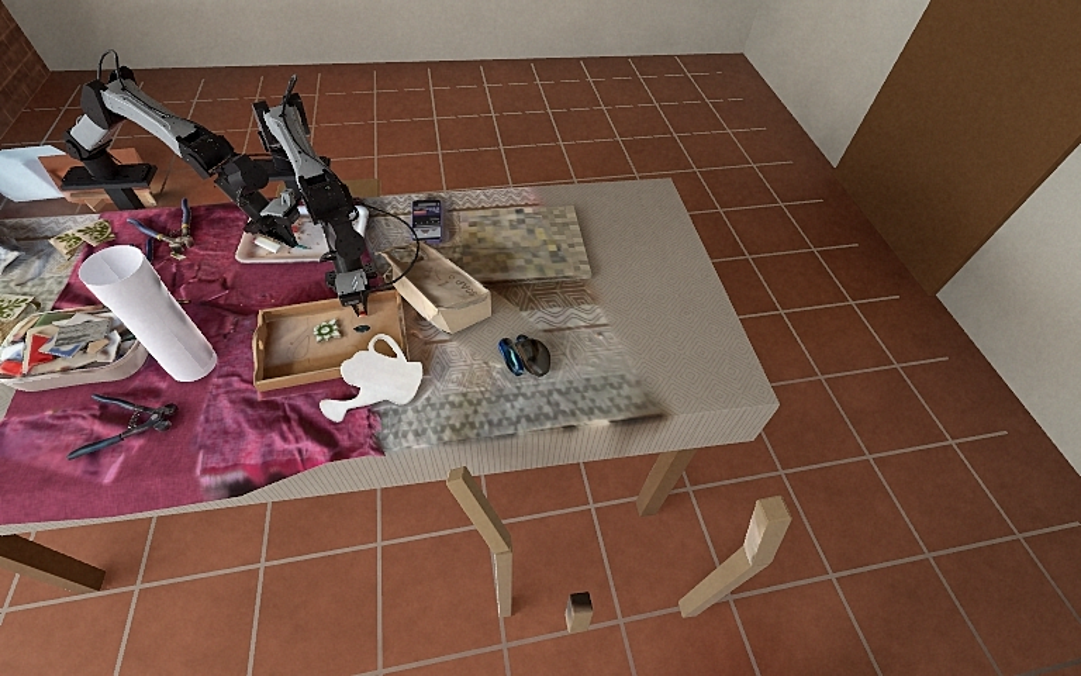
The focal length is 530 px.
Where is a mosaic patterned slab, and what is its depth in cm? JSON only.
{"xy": [489, 245], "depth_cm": 129.1}
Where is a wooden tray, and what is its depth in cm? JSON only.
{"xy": [290, 337], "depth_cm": 110.8}
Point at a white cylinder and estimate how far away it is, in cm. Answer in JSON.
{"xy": [179, 342], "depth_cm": 96.6}
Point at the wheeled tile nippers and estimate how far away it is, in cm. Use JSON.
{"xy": [161, 426], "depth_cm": 96.5}
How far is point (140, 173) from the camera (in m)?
1.398
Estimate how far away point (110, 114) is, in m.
1.114
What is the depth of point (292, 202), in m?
1.163
